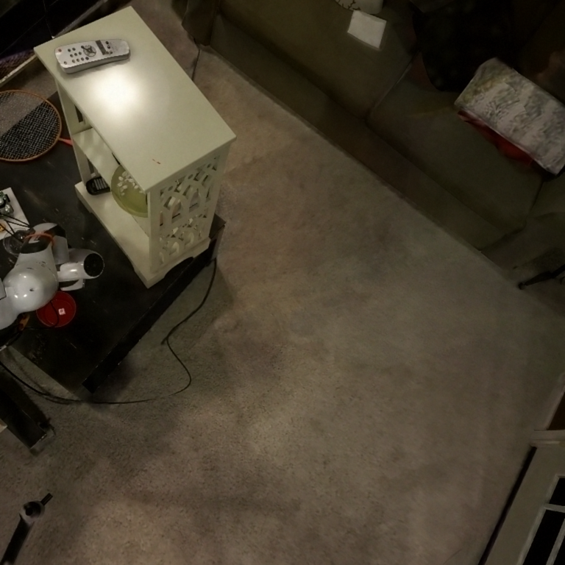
the silver remote longest visible dimension (feet): 0.5
further back: the badminton racket at x=52, y=106 or the yellow green plate at x=132, y=207: badminton racket
the silver remote est. width (feet): 0.2
depth to the white cupboard at x=143, y=90 (feet): 4.0
